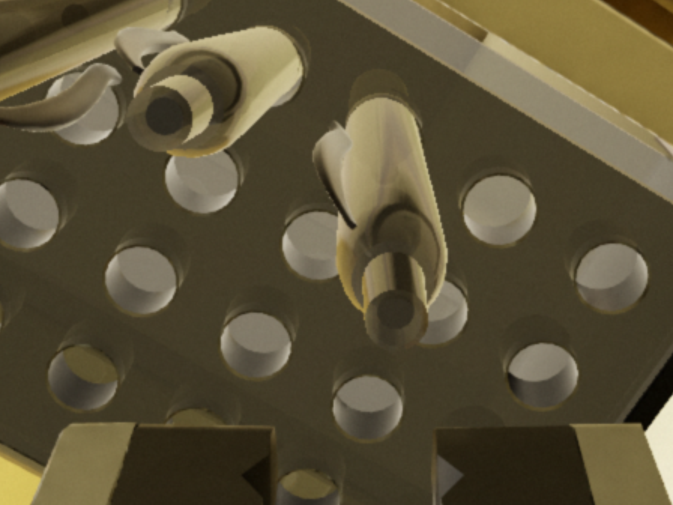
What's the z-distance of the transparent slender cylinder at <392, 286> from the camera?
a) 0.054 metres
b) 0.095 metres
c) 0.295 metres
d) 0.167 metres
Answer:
b
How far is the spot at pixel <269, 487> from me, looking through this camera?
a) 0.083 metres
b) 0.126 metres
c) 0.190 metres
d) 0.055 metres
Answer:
a
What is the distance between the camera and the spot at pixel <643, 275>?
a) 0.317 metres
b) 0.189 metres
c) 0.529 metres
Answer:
b
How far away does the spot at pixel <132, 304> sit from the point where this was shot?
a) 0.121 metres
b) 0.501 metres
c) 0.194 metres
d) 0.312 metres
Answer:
c
